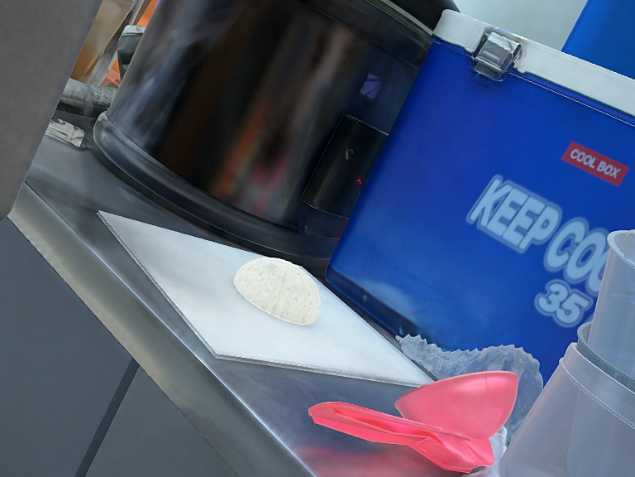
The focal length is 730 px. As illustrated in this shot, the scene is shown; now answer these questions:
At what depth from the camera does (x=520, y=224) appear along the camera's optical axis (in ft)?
2.451

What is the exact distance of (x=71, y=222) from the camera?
2.136 feet

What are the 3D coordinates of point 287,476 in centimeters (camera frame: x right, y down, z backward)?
(-1.9, 14.9, -45.6)

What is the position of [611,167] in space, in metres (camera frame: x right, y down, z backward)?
(0.285, -0.068, -0.703)

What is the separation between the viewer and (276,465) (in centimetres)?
46.2

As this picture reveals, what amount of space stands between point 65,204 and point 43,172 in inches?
3.18

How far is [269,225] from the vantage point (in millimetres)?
866

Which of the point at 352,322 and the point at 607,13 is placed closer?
the point at 352,322

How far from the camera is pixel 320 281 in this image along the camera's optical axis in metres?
0.888

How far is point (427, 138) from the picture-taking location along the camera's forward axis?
0.830 meters

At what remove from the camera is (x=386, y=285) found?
0.837 meters

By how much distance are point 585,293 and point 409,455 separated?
0.270 meters

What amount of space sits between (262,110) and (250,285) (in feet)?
0.804

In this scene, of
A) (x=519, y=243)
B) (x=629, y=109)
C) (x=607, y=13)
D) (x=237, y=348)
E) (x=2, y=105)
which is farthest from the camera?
(x=607, y=13)

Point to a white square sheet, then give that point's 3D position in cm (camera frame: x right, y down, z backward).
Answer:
(171,261), at (-13.5, 2.1, -67.1)

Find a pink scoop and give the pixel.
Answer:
(455, 429)

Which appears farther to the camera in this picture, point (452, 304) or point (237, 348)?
point (452, 304)

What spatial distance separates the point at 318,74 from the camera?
82.7 centimetres

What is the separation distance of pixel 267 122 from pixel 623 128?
37.7 centimetres
